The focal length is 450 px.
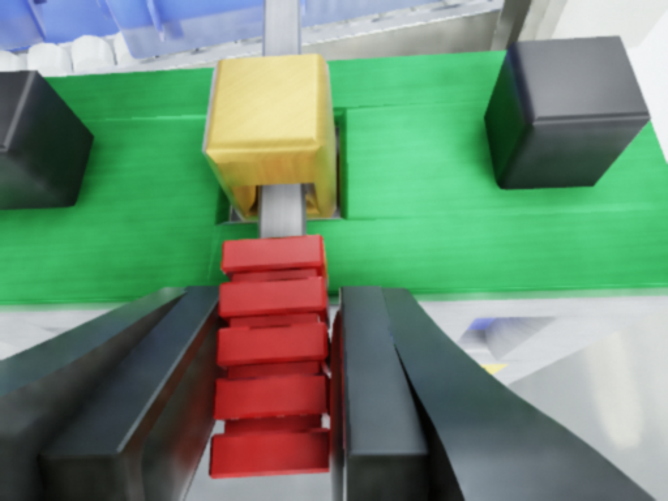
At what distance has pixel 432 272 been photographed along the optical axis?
9.1 centimetres

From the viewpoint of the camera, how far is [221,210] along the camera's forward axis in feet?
0.334

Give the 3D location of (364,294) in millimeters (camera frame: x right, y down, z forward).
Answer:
(6, 8, 81)

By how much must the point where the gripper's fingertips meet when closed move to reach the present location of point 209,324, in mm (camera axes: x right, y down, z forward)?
(-11, -4, -17)

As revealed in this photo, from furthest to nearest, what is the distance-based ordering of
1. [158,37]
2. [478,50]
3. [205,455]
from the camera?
[478,50]
[158,37]
[205,455]

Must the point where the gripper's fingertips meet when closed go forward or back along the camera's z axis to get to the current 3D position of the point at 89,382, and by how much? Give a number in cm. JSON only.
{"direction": "back", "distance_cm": 3.8}

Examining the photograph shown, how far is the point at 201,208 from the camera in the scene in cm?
10.1

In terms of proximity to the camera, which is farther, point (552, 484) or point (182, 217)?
point (182, 217)

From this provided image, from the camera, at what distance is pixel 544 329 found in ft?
0.383

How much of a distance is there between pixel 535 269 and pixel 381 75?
0.061 metres

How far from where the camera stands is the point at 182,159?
10.7 centimetres

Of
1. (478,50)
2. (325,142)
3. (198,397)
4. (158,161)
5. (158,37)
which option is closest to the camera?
(198,397)

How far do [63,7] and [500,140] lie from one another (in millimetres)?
1227

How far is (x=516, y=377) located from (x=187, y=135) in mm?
164

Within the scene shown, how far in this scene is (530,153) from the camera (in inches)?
3.30

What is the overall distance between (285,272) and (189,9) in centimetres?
29.3

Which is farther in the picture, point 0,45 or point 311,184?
point 0,45

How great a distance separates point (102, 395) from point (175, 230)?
5.3 centimetres

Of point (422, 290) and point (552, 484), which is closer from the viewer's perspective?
point (552, 484)

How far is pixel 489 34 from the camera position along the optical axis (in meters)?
0.345

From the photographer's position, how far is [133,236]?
99 mm

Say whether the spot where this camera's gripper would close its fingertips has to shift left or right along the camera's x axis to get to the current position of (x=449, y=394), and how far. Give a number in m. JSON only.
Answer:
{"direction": "right", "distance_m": 0.022}

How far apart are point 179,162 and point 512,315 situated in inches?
3.42

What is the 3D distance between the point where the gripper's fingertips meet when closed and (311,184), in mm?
30

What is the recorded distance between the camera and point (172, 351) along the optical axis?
6.1cm

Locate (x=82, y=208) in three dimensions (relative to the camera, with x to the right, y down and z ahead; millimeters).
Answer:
(-58, -10, 103)

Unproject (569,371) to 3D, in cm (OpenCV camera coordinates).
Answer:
(12.5, 6.4, 23.6)
